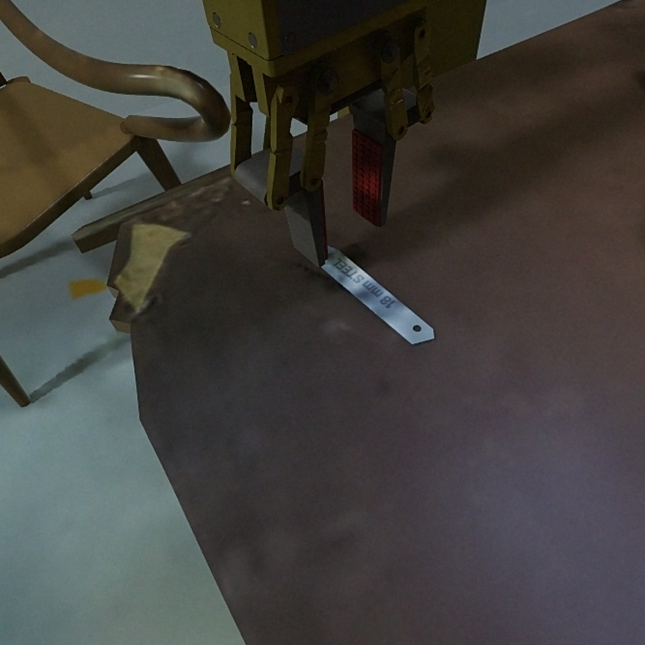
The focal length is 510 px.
point (254, 113) distance from lens: 1756 mm
depth gap point (147, 489) vs the flat silver strip at (347, 269): 683 mm
range to the brown wooden chair at (40, 137): 1002 mm
point (339, 193) distance from viewpoint: 361 mm
depth to point (39, 481): 1022 mm
point (260, 337) depth: 291 mm
point (431, 306) distance to camera: 297 mm
